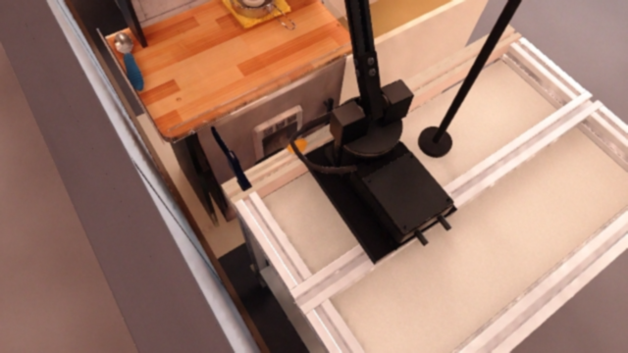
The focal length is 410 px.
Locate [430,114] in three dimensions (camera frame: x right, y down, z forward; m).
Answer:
(0.216, -0.116, 0.766)

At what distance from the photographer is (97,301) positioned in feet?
3.422

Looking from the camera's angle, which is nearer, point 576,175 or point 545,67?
point 576,175

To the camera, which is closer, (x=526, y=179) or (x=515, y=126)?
(x=526, y=179)

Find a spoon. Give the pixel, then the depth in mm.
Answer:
(124, 48), 742 mm

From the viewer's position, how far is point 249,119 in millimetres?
791

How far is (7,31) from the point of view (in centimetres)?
45.6

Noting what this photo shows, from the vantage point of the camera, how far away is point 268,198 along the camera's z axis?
67.5cm

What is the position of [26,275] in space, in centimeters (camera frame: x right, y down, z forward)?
(-74.5, 25.5, 106.5)

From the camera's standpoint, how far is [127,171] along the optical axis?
38.6 cm

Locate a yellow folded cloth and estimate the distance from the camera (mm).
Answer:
(248, 21), 771 mm

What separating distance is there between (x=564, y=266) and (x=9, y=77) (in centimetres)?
161.5

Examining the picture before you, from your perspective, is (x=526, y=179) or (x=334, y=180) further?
(x=526, y=179)

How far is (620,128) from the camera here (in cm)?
72.9

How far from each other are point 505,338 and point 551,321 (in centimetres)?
63.7

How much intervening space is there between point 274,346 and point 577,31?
1555 millimetres

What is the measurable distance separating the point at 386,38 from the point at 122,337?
941mm

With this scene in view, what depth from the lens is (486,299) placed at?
24.28 inches

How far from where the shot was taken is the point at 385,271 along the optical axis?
0.629 metres
